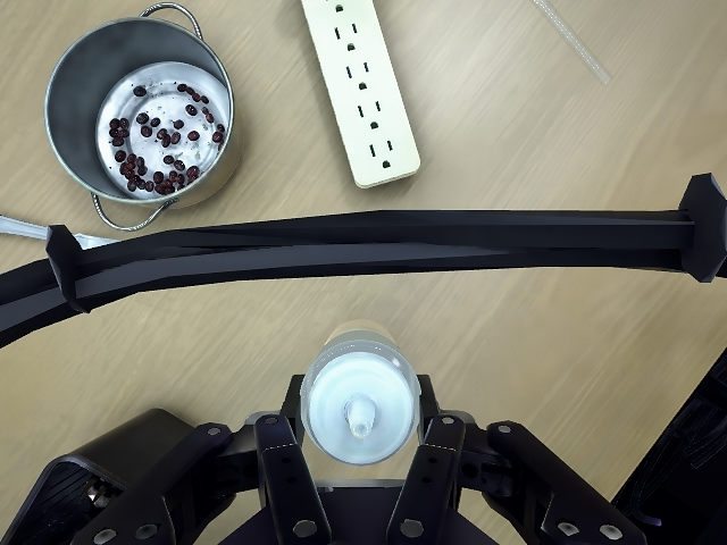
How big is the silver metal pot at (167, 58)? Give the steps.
Actual size ≈ 12.6 cm
Opposite edges: (58, 159), (227, 74)
Apparent size = √((227 − 58)² + (159 − 74)²) = 189 px
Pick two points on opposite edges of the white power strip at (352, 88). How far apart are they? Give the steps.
Actual size ≈ 4.8 cm
Opposite edges: (329, 95), (395, 76)
Apparent size = √((395 − 329)² + (95 − 76)²) = 69 px
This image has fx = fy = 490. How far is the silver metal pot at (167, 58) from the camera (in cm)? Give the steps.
Distance = focal length × actual size ÷ apparent size = 490 × 12.6 ÷ 189 = 32.7 cm
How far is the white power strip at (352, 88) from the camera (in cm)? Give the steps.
Distance = focal length × actual size ÷ apparent size = 490 × 4.8 ÷ 69 = 34.1 cm
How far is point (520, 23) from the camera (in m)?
0.373
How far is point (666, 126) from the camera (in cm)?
37.3
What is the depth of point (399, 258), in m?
0.060
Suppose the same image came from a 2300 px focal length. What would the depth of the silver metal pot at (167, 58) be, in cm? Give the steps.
Distance = focal length × actual size ÷ apparent size = 2300 × 12.6 ÷ 189 = 153.3 cm
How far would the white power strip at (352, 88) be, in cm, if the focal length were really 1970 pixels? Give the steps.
Distance = focal length × actual size ÷ apparent size = 1970 × 4.8 ÷ 69 = 137.0 cm
